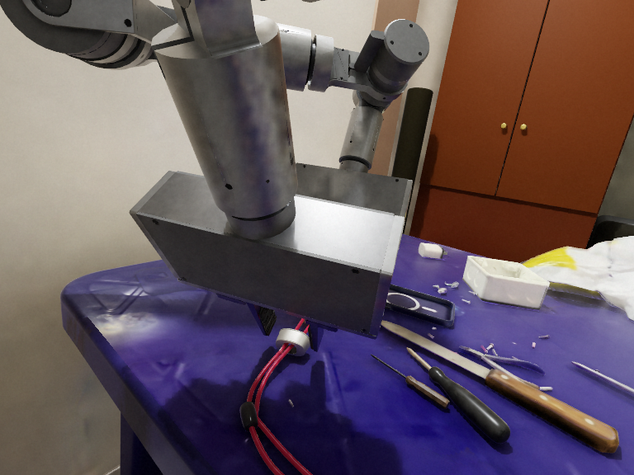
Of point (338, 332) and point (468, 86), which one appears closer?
point (338, 332)

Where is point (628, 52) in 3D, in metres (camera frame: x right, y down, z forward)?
(1.033, -0.612, 1.039)

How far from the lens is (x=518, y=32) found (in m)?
1.224

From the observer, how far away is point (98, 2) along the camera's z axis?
9.65 inches

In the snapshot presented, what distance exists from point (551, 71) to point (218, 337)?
147.5 centimetres

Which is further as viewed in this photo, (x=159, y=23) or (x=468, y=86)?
(x=468, y=86)

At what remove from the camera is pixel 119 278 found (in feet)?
1.471

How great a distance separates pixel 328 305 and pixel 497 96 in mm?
1451

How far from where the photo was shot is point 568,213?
120.3cm

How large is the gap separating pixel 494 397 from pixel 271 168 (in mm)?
315

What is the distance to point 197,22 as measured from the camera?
0.101 meters

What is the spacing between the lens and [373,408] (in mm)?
274

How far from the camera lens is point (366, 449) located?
23.4cm

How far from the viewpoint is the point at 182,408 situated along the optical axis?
250 mm

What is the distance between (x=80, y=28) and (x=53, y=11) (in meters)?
0.020

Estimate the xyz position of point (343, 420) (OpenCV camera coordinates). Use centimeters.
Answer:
(2.2, 14.9, 25.8)

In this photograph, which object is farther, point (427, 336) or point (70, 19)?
point (427, 336)
